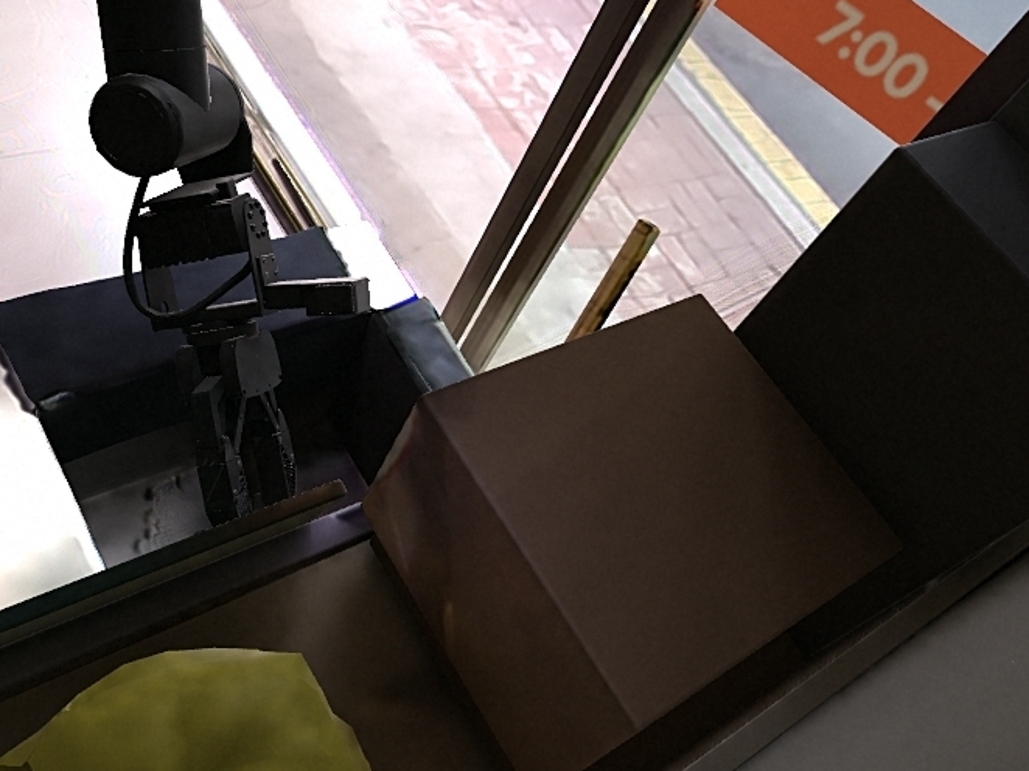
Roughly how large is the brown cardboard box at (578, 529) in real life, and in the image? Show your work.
Physical size ~ 22.4 cm
Endpoints: (433, 630), (780, 390)
Size in the image = sqrt((780 - 433)**2 + (630 - 390)**2) = 422 px
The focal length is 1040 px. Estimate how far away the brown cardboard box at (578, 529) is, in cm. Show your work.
Depth = focal length * physical size / size in the image = 1040 * 22.4 / 422 = 55.2 cm
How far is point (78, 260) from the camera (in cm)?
193.5
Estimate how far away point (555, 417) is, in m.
0.503
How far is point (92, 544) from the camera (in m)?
0.823
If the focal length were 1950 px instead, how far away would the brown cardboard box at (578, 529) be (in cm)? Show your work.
Depth = focal length * physical size / size in the image = 1950 * 22.4 / 422 = 103.5 cm
